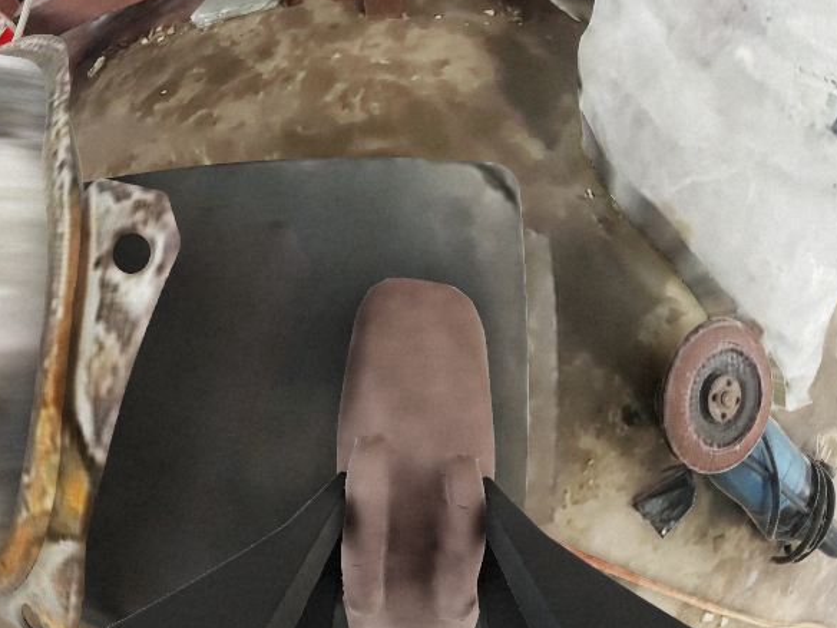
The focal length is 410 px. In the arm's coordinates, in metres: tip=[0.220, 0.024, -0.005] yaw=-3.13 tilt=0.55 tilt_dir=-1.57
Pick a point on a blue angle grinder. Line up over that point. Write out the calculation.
Blue angle grinder: pixel (715, 442)
Where the gripper would land: (412, 470)
Gap right in the picture ≈ 0.208 m
Gap up in the picture ≈ -0.006 m (measured in the arm's xy plane; from this camera angle, the point appears above the landing spot)
Picture right, in the arm's axes = (cos(yaw), sin(yaw)) = (cos(-3.13), sin(-3.13)) = (-1.000, -0.012)
Picture up, in the arm's axes = (-sin(yaw), cos(yaw)) = (0.012, -1.000)
Move = gap right · picture right + gap up · picture up = 0.208 · (-1.000, -0.012) + (-0.006) · (0.012, -1.000) = (-0.208, 0.004) m
New position = tip + move = (0.220, 0.024) + (-0.208, 0.004) = (0.012, 0.028) m
Distance to move = √((-0.208)² + 0.004²) = 0.208 m
Lined up to begin with (within 0.02 m)? 0.208 ≥ 0.02, so no
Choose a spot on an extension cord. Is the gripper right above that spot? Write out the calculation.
Extension cord: pixel (592, 559)
Where the gripper would land: (412, 470)
Gap right in the picture ≈ 0.162 m
Gap up in the picture ≈ -0.117 m
Picture right, in the arm's axes = (cos(yaw), sin(yaw)) = (cos(-3.13), sin(-3.13)) = (-1.000, -0.012)
Picture up, in the arm's axes = (-sin(yaw), cos(yaw)) = (0.012, -1.000)
Move = gap right · picture right + gap up · picture up = 0.162 · (-1.000, -0.012) + (-0.117) · (0.012, -1.000) = (-0.163, 0.115) m
New position = tip + move = (0.220, 0.024) + (-0.163, 0.115) = (0.057, 0.139) m
Distance to move = √((-0.163)² + 0.115²) = 0.199 m
Lined up (within 0.02 m)? 0.199 ≥ 0.02, so no
